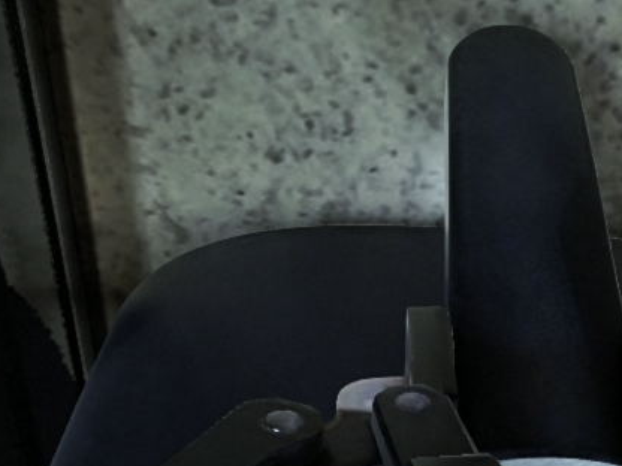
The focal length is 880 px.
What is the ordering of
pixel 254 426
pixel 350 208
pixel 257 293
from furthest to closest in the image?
pixel 350 208 → pixel 257 293 → pixel 254 426

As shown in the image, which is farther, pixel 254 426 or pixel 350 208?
pixel 350 208

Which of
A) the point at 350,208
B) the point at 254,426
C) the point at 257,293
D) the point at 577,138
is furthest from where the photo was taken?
the point at 350,208

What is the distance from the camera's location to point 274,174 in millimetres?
288

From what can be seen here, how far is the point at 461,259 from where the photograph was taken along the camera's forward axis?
0.558ft

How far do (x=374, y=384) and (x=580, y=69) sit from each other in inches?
6.07

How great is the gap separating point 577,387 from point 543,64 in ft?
0.318

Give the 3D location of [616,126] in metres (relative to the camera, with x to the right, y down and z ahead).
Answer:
(0.095, -0.034, 0.267)

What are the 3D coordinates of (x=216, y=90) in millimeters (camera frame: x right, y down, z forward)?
(-28, -43, 275)

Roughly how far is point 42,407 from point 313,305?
0.099 metres

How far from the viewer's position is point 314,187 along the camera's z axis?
0.290 metres

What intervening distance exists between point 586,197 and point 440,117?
0.319 feet

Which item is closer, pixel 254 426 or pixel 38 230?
pixel 254 426

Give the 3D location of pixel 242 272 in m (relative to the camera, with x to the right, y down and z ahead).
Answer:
(-0.020, 0.012, 0.268)

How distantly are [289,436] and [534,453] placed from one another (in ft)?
0.142

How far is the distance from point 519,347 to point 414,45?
0.436 ft

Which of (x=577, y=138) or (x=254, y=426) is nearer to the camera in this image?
(x=254, y=426)

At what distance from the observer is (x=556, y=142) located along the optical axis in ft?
0.628

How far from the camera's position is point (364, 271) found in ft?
0.851

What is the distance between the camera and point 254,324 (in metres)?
0.244

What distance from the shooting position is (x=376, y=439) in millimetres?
127

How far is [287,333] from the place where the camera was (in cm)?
23.8

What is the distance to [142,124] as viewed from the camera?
284mm
